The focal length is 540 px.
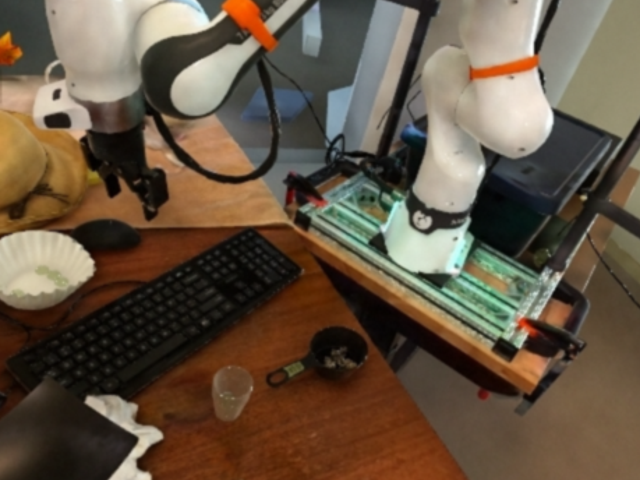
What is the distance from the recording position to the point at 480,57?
77.4 cm

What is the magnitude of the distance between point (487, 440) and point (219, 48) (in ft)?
5.123

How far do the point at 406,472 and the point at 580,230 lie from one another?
634 millimetres

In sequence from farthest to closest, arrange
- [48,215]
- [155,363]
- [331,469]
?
1. [48,215]
2. [155,363]
3. [331,469]

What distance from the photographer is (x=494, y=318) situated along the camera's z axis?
984 millimetres

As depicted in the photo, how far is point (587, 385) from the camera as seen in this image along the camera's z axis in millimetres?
2000

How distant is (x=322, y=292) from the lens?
94.2 cm

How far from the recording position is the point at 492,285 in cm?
112.3

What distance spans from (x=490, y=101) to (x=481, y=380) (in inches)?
20.33

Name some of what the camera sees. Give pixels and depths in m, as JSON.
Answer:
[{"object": "straw hat", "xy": [2, 176], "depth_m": 0.839}, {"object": "black cup", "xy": [294, 369], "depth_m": 0.754}, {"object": "black computer mouse", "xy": [130, 236], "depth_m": 0.911}, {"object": "black keyboard", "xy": [243, 260], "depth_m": 0.928}, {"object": "white fluted bowl", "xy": [31, 247], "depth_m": 0.836}]

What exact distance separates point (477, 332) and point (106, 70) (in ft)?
2.429

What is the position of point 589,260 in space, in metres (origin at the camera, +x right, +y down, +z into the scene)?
(0.638, 0.048, 1.275)

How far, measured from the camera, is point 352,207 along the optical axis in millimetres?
1166

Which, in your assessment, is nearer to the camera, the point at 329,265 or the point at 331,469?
the point at 331,469

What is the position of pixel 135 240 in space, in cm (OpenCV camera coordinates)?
(-31.5, 0.1, 91.9)

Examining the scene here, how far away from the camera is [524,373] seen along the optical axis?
0.949 metres

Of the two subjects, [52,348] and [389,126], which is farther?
[389,126]

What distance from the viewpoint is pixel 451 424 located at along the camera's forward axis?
1.728 metres
